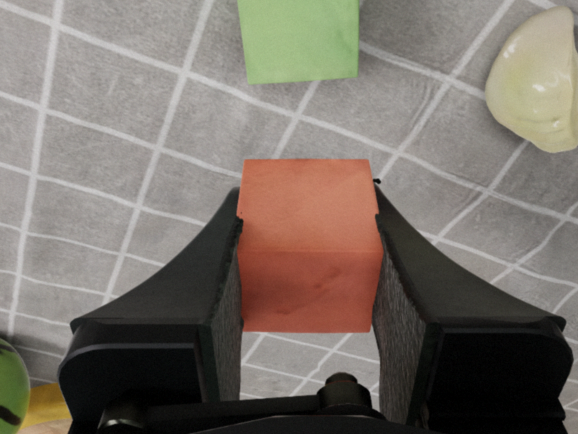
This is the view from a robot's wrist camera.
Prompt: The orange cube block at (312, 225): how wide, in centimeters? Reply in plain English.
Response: The width of the orange cube block at (312, 225) is 3.3 cm.

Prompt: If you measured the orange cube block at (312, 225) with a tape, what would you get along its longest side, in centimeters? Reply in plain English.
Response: At full length, the orange cube block at (312, 225) measures close to 4.7 cm.

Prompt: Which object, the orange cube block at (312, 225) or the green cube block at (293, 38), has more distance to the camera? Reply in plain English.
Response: Between the green cube block at (293, 38) and the orange cube block at (312, 225), the one that lies farther from the camera is the green cube block.

